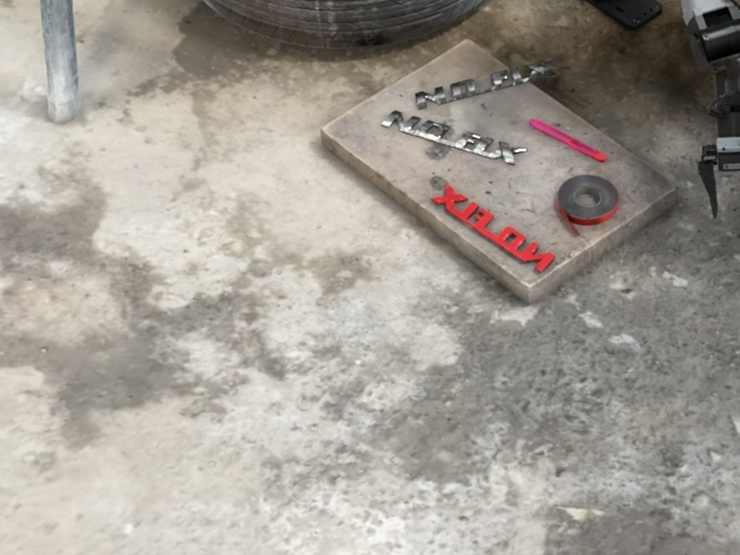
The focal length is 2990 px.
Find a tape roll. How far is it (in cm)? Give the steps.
Position in the image: (582, 184)
Endpoints: (561, 214), (614, 185)
Span in pixels = √((614 − 561)² + (214 − 185)²) = 60 px
Real span ≈ 9.1 cm
Depth = focal length × real span / span in pixels = 2990 × 9.1 / 60 = 453.5 cm
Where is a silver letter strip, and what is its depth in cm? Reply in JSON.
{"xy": [468, 138], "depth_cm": 440.9}
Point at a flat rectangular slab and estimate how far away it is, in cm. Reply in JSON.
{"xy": [372, 146], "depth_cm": 442.4}
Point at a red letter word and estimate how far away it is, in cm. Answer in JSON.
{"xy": [529, 258], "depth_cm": 422.3}
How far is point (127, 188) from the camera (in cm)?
445.7
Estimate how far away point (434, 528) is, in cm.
395.4
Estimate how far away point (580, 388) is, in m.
4.11
